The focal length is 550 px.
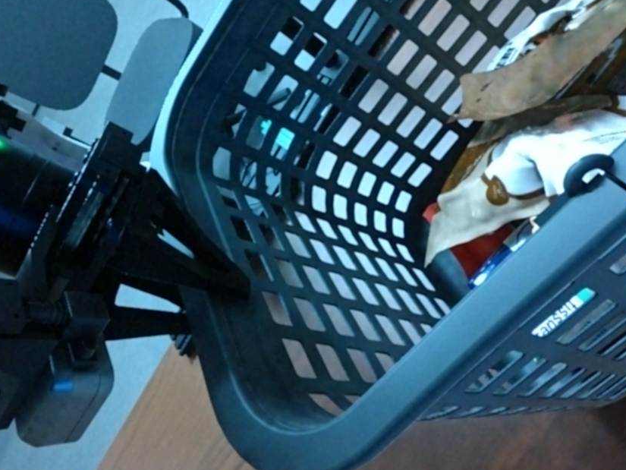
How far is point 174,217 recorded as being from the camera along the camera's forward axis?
0.281 metres

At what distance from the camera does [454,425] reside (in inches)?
19.27

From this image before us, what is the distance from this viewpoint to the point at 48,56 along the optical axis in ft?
6.052

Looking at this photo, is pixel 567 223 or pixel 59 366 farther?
pixel 59 366

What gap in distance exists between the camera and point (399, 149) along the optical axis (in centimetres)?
47.1

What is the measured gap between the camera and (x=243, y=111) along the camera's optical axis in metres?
2.035

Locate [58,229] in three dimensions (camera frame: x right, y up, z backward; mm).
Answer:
(-105, 2, -222)

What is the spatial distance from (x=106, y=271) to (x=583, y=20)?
31.5cm

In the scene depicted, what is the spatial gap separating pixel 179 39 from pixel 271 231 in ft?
4.141

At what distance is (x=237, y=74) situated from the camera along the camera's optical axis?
1.263 feet

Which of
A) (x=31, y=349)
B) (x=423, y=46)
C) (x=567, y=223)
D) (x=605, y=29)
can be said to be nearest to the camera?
(x=567, y=223)

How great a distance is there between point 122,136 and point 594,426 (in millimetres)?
387

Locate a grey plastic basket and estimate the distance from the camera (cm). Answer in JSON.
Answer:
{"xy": [619, 364], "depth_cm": 28.7}

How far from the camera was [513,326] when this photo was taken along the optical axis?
0.514 ft

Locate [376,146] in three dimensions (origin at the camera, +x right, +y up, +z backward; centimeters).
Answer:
(5.3, 7.4, -46.2)

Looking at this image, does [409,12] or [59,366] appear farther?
[409,12]

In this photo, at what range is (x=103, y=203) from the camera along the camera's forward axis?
10.40 inches

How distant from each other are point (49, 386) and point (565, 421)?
385mm
